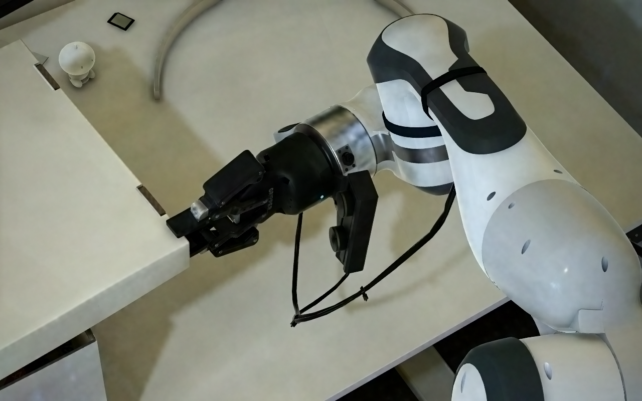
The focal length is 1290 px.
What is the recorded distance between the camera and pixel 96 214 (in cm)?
126.4

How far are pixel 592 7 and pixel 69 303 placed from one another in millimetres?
1194

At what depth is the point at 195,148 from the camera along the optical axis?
1753mm

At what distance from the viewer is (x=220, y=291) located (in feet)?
5.34

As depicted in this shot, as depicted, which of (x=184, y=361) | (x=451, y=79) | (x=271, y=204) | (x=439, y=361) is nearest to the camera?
(x=451, y=79)

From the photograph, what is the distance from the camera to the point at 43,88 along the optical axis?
1352 millimetres

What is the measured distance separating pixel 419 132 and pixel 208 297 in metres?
0.47

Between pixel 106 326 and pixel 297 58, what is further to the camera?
pixel 297 58

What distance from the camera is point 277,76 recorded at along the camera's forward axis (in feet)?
6.03

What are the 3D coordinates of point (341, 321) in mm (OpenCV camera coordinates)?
(25, 152, 1615)

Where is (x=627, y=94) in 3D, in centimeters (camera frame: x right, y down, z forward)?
(50.4, -17.3, 211.9)

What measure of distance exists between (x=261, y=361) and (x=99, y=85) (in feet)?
1.59

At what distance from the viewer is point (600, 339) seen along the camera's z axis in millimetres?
991

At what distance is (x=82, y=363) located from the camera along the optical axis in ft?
4.25

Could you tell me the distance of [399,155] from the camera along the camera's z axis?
51.50 inches

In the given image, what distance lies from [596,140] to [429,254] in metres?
0.32

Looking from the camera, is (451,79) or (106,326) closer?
(451,79)
